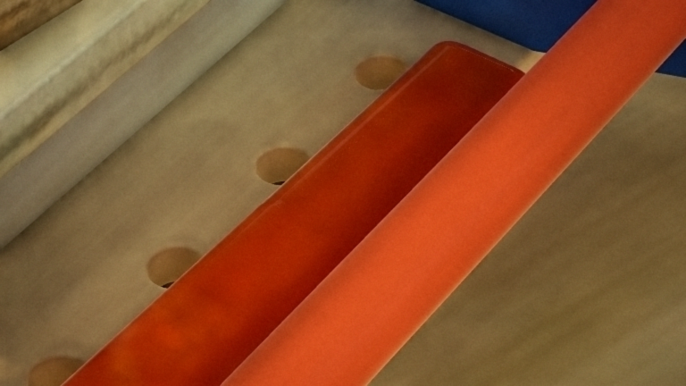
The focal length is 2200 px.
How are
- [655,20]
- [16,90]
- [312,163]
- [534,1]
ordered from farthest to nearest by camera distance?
[534,1] → [312,163] → [655,20] → [16,90]

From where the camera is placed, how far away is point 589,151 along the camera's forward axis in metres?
0.54

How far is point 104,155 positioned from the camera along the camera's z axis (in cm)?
52.1

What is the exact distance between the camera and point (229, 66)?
1.793 ft

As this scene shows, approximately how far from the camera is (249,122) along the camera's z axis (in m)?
0.53

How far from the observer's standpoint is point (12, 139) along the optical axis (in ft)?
1.23

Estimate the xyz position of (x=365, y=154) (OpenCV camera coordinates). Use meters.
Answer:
(0.005, -0.009, 0.504)

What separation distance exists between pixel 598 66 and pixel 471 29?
0.334 ft

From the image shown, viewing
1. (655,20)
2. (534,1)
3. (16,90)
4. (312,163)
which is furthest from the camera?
(534,1)

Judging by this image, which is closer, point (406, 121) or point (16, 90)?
point (16, 90)

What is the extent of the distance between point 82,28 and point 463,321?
5.76 inches

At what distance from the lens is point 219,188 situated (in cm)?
51.4

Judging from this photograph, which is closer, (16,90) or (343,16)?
(16,90)

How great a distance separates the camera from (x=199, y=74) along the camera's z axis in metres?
0.54

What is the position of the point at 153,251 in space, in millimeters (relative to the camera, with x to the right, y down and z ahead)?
(-43, 13, 500)

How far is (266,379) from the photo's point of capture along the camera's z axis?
39.3 cm

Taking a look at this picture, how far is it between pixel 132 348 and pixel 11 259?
0.05m

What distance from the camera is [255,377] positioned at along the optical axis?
0.39 metres

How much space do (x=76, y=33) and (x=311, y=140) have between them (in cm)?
14.7

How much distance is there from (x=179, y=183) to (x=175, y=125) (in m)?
0.02

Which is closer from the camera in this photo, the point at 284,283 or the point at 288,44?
the point at 284,283

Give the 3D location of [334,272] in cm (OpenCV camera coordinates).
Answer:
(-0.2, 1.5, 41.6)

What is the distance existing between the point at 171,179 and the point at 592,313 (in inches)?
4.06
